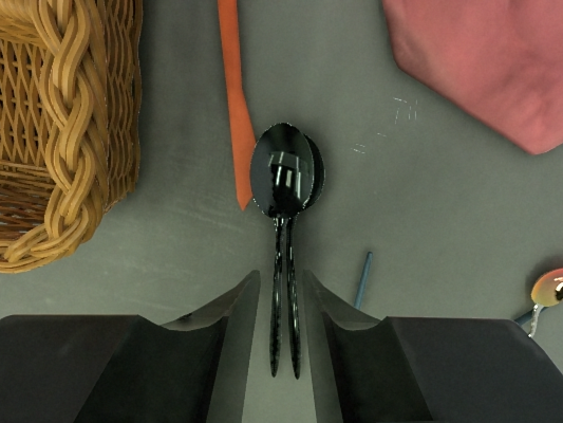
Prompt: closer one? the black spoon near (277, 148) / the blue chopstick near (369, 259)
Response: The black spoon

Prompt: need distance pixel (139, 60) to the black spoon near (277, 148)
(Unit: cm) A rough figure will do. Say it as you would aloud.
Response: Nine centimetres

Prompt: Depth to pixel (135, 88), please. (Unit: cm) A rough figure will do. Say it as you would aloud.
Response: Thirteen centimetres

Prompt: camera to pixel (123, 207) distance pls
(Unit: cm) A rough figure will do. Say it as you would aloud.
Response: Sixteen centimetres

